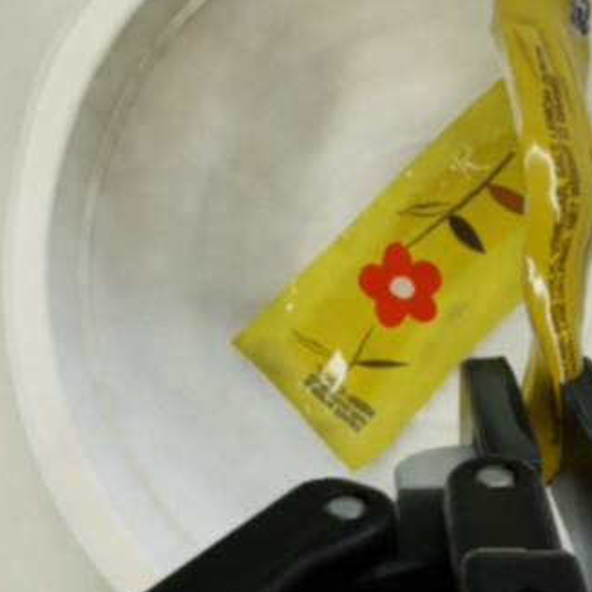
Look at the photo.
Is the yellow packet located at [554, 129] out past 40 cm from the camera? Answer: No.
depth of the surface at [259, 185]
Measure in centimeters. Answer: About 21.7 cm.
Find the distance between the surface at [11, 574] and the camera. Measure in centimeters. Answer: About 22.4 cm.
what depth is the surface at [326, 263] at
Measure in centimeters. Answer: About 21.4 cm.
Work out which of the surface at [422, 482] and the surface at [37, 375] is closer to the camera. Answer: The surface at [422, 482].
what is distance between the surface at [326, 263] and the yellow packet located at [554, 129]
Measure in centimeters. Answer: About 6.9 cm.
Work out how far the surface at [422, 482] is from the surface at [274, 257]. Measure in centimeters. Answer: About 9.4 cm.
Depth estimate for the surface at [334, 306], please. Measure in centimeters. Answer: About 21.3 cm.
